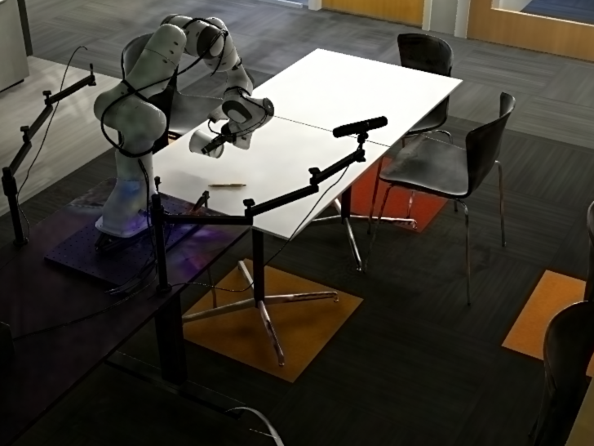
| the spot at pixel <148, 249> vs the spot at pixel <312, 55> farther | the spot at pixel <312, 55> |
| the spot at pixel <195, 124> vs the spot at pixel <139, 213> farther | the spot at pixel <195, 124> |
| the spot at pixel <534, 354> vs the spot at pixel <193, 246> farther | the spot at pixel <534, 354> |
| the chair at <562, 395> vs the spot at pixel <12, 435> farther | the chair at <562, 395> |
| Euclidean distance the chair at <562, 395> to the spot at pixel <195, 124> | 2.38 m |
